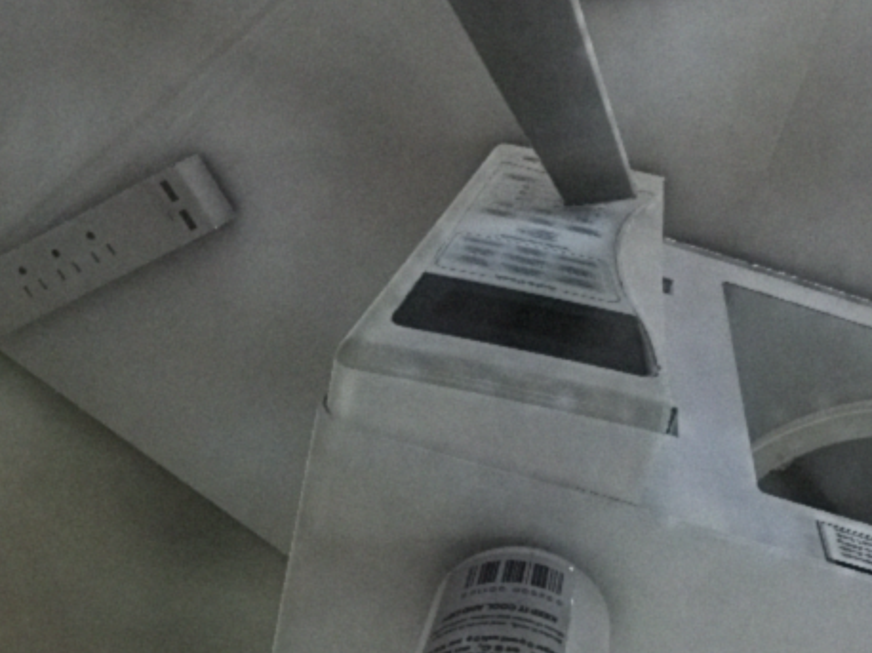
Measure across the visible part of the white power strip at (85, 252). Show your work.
True size ≈ 4.2 cm
Edges: (70, 221), (102, 285)
Apparent size = √((102 - 70)² + (285 - 221)²) = 72 px
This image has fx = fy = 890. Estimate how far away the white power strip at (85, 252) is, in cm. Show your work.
Depth = focal length · true size / apparent size = 890 · 4.2 / 72 = 51.9 cm
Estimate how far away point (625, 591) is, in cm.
28.7
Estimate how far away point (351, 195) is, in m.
0.554
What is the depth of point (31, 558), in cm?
58.0
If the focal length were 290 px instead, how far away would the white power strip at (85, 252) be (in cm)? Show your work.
Depth = focal length · true size / apparent size = 290 · 4.2 / 72 = 16.9 cm
